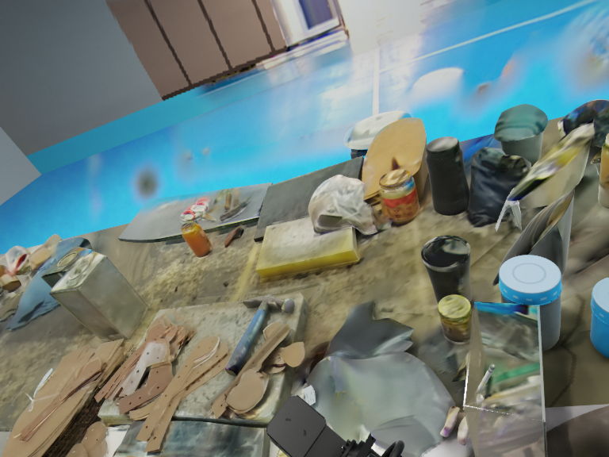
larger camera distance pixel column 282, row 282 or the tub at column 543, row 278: pixel column 282, row 282
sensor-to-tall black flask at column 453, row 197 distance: 38.7 inches
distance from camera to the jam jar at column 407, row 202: 40.9 inches
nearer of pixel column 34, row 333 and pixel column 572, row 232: pixel column 572, row 232
